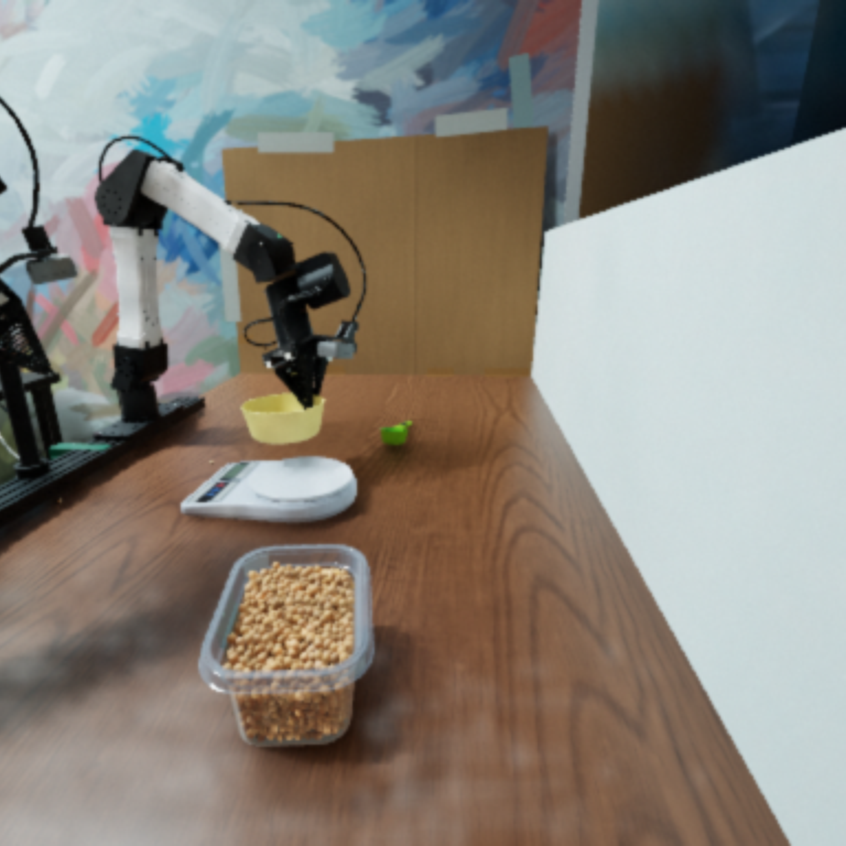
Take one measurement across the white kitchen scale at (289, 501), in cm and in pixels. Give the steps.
Actual size ≈ 22.3 cm
Edges: (196, 489), (356, 489)
Apparent size = 356 - 196 = 160 px
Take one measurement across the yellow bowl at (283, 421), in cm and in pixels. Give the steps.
Actual size ≈ 10.3 cm
Edges: (247, 418), (321, 418)
Apparent size = 321 - 247 = 74 px
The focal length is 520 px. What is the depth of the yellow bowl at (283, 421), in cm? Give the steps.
Depth = focal length * actual size / apparent size = 520 * 10.3 / 74 = 72.4 cm
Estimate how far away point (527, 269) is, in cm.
131.2
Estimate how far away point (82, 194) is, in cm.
147.0
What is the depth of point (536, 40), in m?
1.181
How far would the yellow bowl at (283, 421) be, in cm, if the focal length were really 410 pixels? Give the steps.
Depth = focal length * actual size / apparent size = 410 * 10.3 / 74 = 57.1 cm
